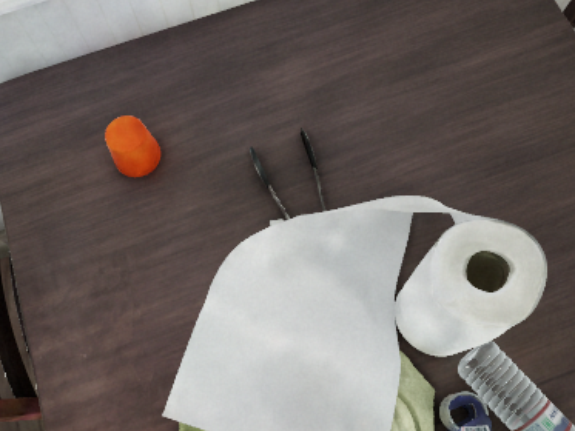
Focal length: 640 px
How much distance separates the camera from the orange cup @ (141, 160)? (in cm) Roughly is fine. 98
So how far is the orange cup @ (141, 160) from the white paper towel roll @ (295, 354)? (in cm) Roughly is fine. 38
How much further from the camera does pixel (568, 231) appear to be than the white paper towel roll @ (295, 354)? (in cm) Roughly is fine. 15
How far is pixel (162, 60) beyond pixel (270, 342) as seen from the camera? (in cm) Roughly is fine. 26
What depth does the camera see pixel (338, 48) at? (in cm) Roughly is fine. 109
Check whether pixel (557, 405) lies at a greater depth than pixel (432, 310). Yes
